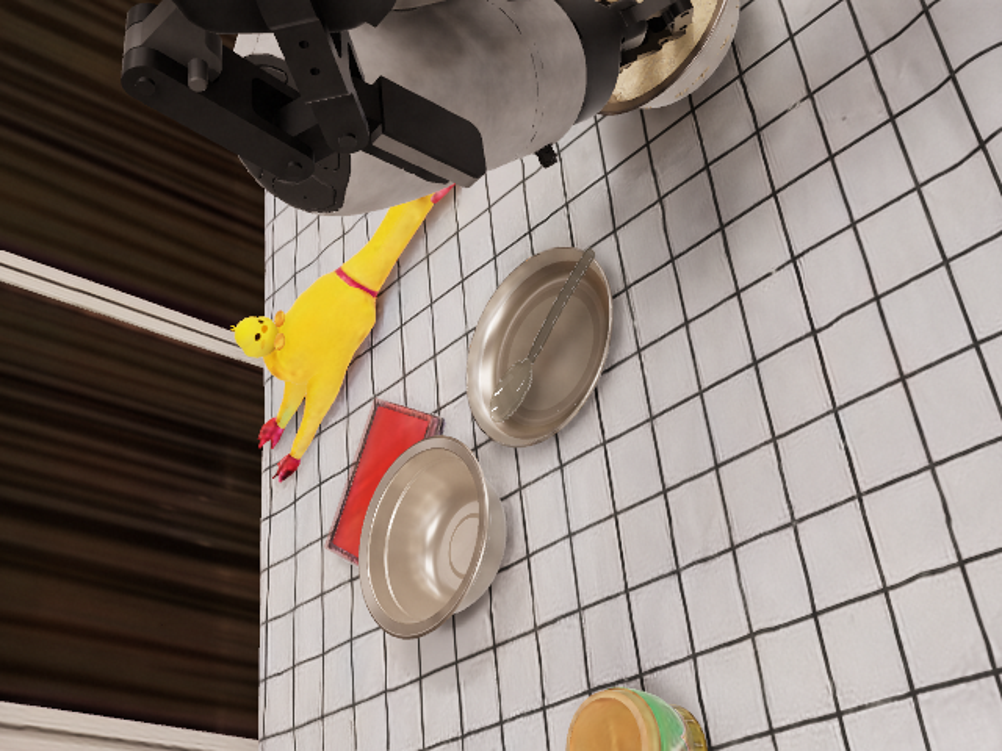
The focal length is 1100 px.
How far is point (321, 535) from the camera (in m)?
0.89
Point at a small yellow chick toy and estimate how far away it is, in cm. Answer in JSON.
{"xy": [252, 337], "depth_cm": 88.4}
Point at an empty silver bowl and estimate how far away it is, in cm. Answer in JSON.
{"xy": [409, 540], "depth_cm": 77.0}
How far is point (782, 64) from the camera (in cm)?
65.7
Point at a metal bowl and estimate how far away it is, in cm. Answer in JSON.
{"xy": [716, 25], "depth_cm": 64.4}
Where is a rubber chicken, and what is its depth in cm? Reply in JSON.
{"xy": [349, 309], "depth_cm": 88.3}
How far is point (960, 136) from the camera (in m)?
0.55
